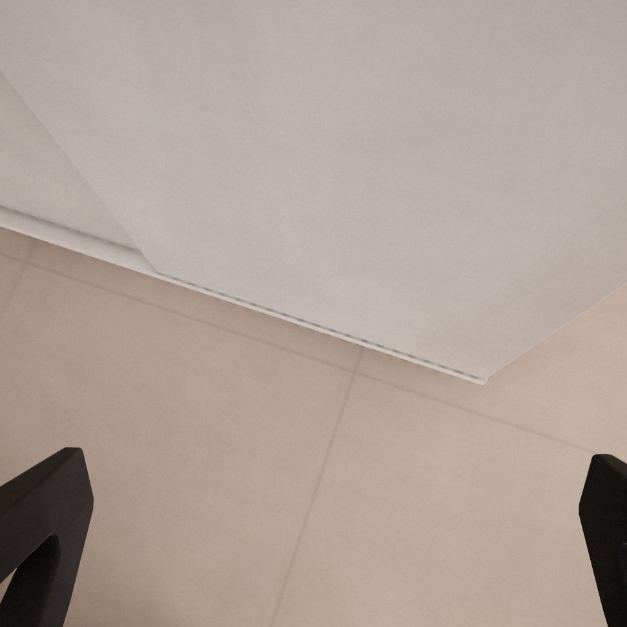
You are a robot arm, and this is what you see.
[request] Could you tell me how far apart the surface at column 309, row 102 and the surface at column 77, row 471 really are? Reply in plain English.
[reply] Straight line: 9.0 inches.
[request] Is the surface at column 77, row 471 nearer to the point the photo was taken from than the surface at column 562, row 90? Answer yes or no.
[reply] Yes
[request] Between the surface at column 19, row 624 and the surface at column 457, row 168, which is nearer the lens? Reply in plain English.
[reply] the surface at column 19, row 624
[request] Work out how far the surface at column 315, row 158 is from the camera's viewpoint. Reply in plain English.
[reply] Its depth is about 13.6 inches.
